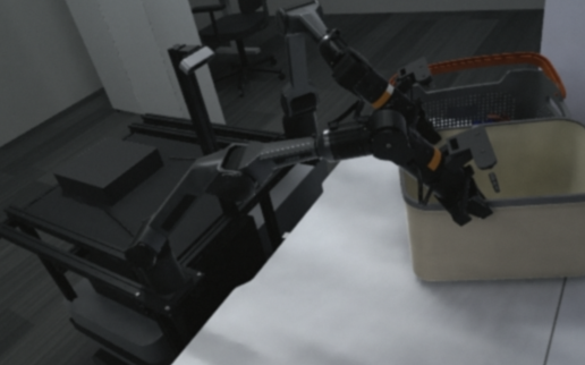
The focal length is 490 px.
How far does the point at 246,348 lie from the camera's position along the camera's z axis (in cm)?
93.3

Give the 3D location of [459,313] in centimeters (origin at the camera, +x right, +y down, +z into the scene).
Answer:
(30.7, 24.1, 91.1)

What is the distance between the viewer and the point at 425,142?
76.0 cm

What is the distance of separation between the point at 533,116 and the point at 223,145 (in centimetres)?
89.7

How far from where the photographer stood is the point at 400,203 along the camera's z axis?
120.3 centimetres

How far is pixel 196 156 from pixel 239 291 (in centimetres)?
65.3

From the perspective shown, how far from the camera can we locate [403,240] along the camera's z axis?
3.593 ft

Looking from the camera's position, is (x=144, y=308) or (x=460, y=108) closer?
(x=144, y=308)

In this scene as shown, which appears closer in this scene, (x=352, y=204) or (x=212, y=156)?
(x=212, y=156)

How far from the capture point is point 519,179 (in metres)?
1.067

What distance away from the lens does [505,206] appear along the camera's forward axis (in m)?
0.823

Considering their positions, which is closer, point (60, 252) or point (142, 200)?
point (60, 252)

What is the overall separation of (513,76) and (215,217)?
0.825 metres

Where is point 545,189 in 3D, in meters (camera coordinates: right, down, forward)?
(0.540, 0.016, 1.072)

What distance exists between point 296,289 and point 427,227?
316 millimetres

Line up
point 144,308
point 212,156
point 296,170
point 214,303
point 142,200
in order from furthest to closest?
1. point 296,170
2. point 214,303
3. point 142,200
4. point 144,308
5. point 212,156

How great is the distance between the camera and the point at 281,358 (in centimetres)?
90.0

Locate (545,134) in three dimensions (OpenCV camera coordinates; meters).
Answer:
(0.506, -0.096, 1.008)

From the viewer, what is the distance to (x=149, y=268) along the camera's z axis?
96.0cm

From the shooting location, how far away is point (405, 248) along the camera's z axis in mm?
1074

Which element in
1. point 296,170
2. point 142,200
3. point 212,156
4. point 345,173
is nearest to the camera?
point 212,156

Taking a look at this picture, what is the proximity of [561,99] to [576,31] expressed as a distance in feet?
0.903

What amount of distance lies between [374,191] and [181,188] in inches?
22.51
